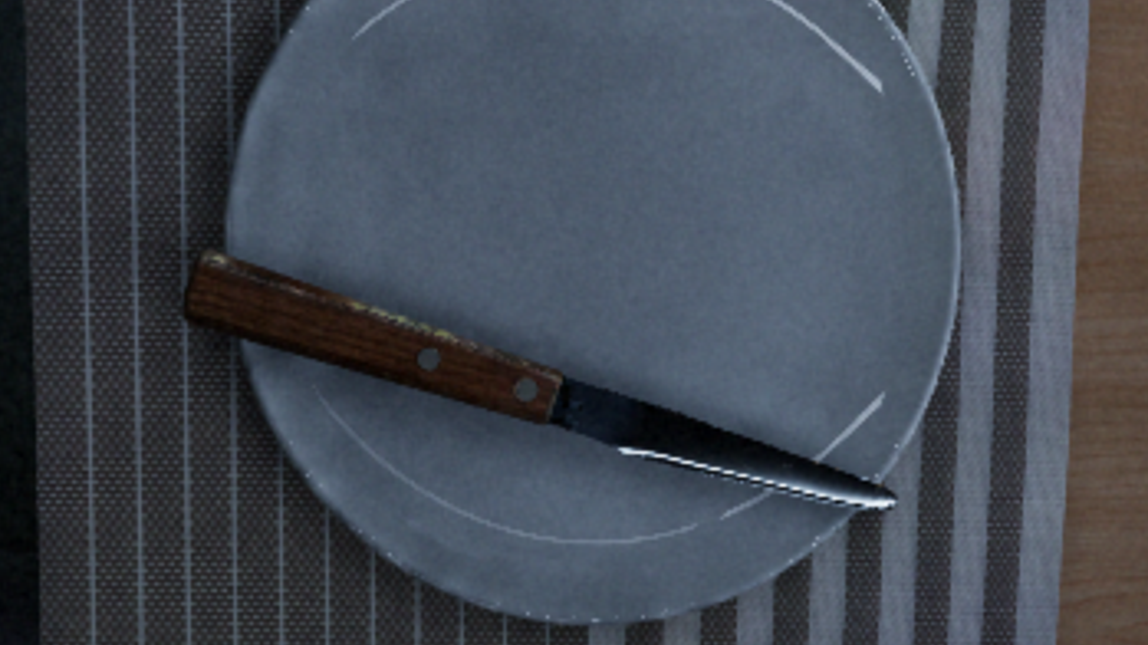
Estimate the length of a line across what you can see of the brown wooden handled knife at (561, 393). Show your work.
Physical size ~ 19.9 cm
Endpoints: (188, 283), (894, 492)
Apparent size = sqrt((894 - 188)**2 + (492 - 283)**2) = 736 px
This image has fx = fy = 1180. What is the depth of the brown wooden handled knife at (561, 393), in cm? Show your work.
Distance = focal length * physical size / apparent size = 1180 * 19.9 / 736 = 31.9 cm
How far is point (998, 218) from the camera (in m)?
0.350
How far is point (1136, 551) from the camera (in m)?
0.370
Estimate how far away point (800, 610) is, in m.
0.352
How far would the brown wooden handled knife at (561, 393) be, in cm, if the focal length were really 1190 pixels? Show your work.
Distance = focal length * physical size / apparent size = 1190 * 19.9 / 736 = 32.2 cm
